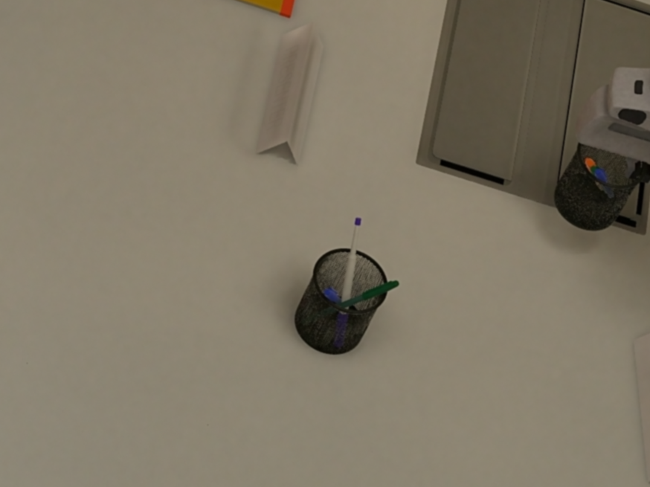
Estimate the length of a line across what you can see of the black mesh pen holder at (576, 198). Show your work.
Physical size: about 8.4 cm
Edges: (565, 171), (626, 202)
Size in pixels = sqrt((626 - 565)^2 + (202 - 171)^2) = 68 px
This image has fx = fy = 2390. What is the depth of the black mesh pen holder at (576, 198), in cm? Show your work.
Distance = focal length * physical size / size in pixels = 2390 * 8.4 / 68 = 295.2 cm
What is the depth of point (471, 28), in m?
3.172
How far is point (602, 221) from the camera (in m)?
2.928
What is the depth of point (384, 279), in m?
2.773
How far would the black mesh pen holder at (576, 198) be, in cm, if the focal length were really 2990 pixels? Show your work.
Distance = focal length * physical size / size in pixels = 2990 * 8.4 / 68 = 369.4 cm
